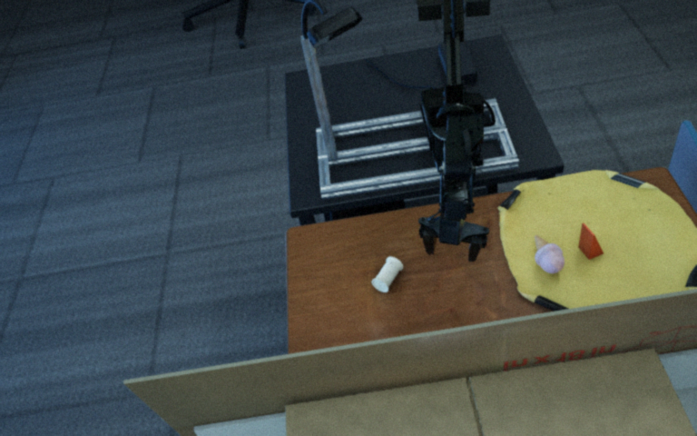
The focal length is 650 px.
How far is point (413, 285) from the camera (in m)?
1.02
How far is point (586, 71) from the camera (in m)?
2.45
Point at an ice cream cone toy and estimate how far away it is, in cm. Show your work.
Location: (548, 254)
Edges: (549, 243), (549, 273)
Apparent size = 273 - 243 = 30 px
True size ≈ 4.6 cm
Distance from the camera = focal length · true size / apparent size = 650 · 4.6 / 30 = 99.7 cm
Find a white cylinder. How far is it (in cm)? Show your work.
Location: (381, 280)
Edges: (377, 289), (397, 258)
Apparent size = √((397 - 377)² + (289 - 258)²) = 37 px
True size ≈ 5.7 cm
Distance from the camera = focal length · true size / apparent size = 650 · 5.7 / 37 = 100.1 cm
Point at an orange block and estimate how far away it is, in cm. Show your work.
Location: (590, 247)
Edges: (580, 229), (594, 256)
Apparent size = √((594 - 580)² + (256 - 229)²) = 30 px
True size ≈ 4.8 cm
Distance from the camera = focal length · true size / apparent size = 650 · 4.8 / 30 = 104.0 cm
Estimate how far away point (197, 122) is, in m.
2.60
